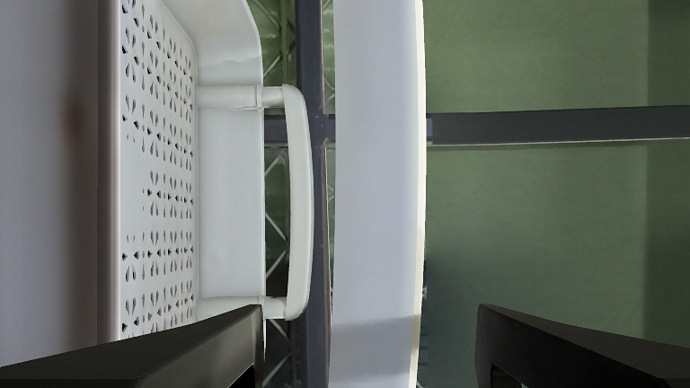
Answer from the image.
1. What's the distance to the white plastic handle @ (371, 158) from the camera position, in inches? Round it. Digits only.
5
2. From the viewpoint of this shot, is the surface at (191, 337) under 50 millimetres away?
no
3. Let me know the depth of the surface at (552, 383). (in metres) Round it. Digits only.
0.10
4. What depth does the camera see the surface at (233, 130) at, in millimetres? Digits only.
565
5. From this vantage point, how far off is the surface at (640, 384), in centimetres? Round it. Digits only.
7
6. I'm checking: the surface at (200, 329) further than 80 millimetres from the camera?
yes
